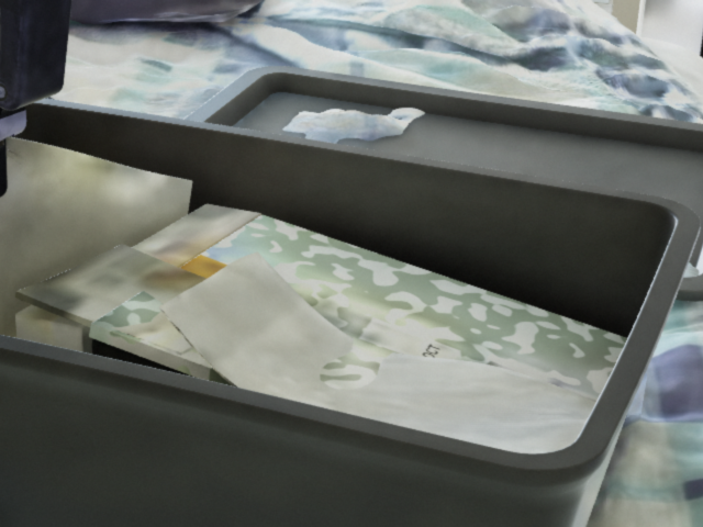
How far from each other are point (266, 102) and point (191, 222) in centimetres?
36.6

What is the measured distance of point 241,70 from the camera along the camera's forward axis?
3.792 feet

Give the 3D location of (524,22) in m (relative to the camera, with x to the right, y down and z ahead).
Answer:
(0.157, -0.219, 1.302)

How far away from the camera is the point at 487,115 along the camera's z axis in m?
1.011

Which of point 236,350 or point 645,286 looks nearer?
point 236,350

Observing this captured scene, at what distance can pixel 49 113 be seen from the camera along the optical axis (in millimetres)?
743

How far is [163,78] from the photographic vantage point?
3.726ft

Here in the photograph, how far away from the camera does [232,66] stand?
45.75 inches

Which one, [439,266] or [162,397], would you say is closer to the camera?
[162,397]

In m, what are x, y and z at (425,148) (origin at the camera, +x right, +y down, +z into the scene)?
(0.050, -0.077, 0.962)

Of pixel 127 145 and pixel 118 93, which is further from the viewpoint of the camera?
pixel 118 93

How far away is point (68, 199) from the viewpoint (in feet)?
1.972

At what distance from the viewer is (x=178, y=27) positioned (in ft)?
4.087

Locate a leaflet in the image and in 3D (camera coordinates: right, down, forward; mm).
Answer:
(95, 281), at (-104, 7, 580)

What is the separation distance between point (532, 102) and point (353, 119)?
130mm

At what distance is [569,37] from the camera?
1.264 m

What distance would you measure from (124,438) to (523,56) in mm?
772

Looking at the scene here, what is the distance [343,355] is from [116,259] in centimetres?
10.7
